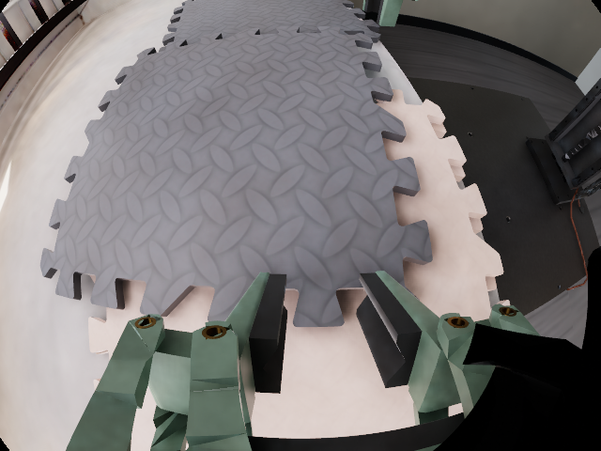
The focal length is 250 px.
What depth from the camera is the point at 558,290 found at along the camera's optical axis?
0.968 ft

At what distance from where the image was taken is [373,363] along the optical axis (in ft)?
0.406

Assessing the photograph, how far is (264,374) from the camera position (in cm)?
6.3

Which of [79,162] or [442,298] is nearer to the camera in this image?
[442,298]

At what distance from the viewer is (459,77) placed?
1034 mm

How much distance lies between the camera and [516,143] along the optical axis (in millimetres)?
411

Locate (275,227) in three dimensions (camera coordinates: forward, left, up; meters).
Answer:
(0.143, 0.014, -0.001)

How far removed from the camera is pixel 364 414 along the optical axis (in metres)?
0.113

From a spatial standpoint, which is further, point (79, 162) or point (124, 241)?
point (79, 162)

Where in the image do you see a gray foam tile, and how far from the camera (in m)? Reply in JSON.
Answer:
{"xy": [259, 154], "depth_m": 0.161}

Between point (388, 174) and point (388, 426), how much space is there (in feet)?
0.516

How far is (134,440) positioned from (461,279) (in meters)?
0.245

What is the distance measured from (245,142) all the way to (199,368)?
0.152 m

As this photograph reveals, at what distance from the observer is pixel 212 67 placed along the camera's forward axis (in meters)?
0.201

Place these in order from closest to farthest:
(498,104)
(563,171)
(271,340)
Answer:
(271,340)
(563,171)
(498,104)

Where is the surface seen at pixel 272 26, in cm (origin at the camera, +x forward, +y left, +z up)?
(25.5, 3.6, 25.6)

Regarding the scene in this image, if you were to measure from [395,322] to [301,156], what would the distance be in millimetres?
122

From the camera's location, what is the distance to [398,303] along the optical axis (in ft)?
0.259
